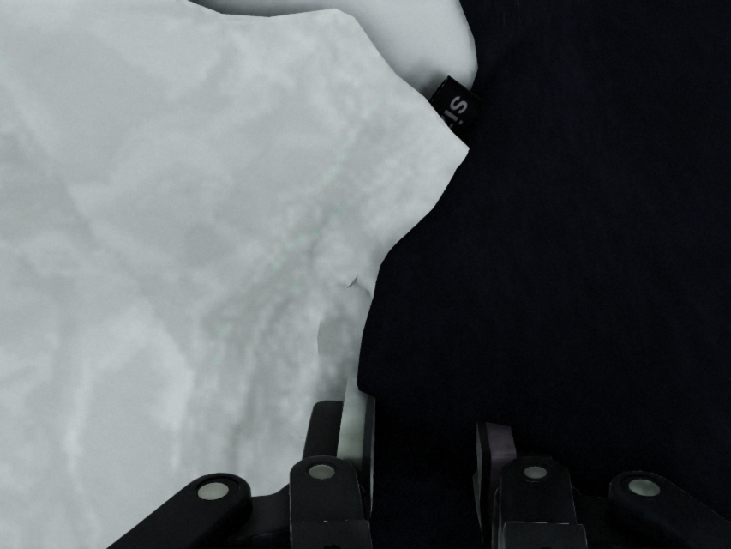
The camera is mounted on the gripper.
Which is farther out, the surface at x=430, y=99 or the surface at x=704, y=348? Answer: surface at x=430, y=99
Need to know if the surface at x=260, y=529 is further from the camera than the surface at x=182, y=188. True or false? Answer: false
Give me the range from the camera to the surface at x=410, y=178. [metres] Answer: 0.193
